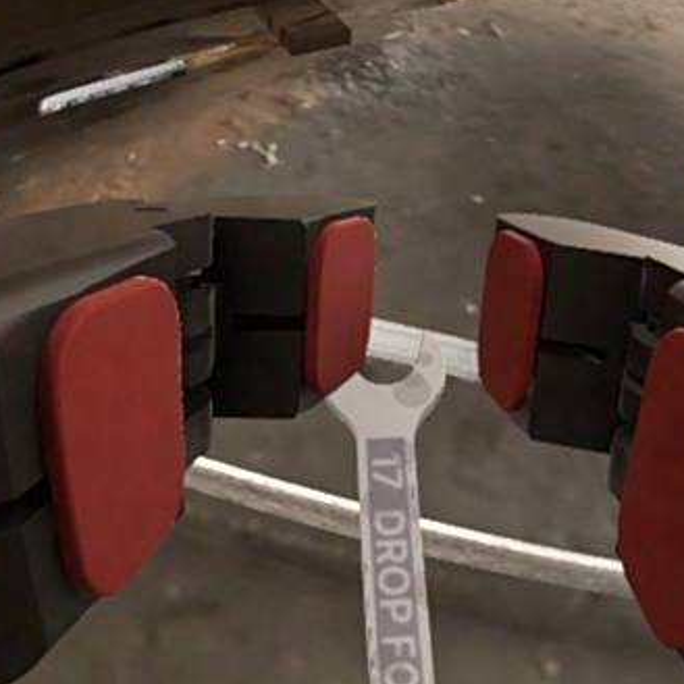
Q: For the silver open end spanner @ (404, 680) and pixel (597, 290), which is farther from the camera?
A: the silver open end spanner @ (404, 680)
Q: farther from camera: pixel (198, 464) or pixel (281, 267)?
A: pixel (198, 464)
Q: Depth comparison between pixel (175, 425) and pixel (200, 258): which is farther?
A: pixel (200, 258)
